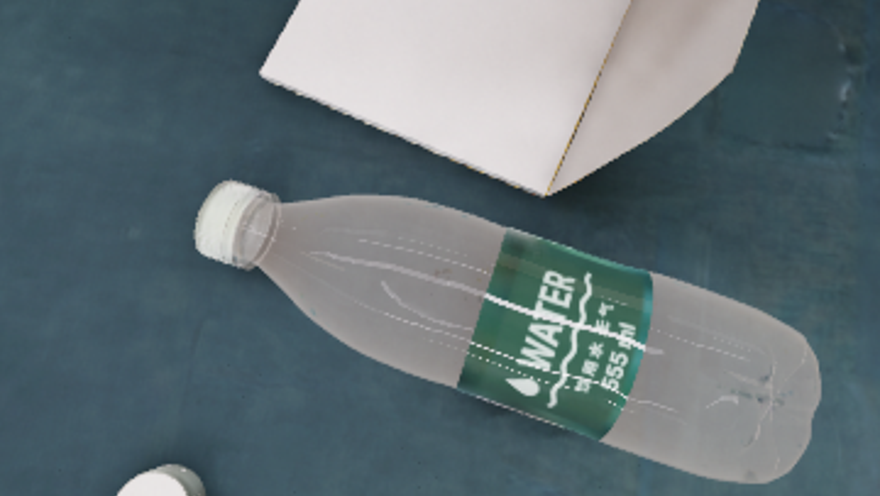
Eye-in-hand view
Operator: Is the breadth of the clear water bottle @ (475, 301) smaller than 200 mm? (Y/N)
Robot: Y
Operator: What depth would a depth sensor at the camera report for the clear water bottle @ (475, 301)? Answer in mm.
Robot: Approximately 200 mm.
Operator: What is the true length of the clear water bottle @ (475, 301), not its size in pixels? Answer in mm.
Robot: It measures roughly 210 mm.
